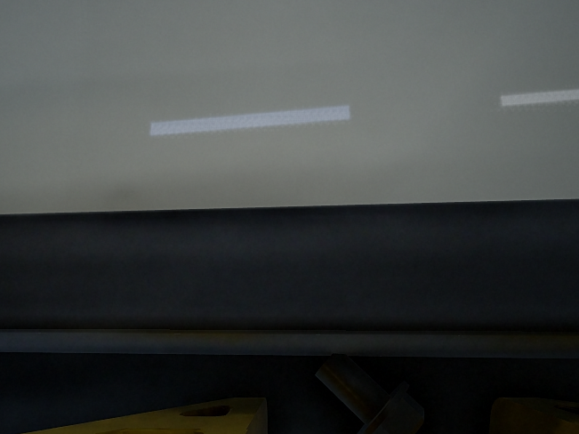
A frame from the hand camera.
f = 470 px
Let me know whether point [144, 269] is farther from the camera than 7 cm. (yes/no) No.
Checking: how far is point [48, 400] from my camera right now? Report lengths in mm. 87 mm.
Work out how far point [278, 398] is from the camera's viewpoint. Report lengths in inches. 3.2 in.
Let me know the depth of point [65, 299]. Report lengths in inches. 2.0 in.
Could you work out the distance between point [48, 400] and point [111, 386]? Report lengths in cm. 1.2 cm.
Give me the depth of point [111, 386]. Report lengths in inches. 3.4 in.
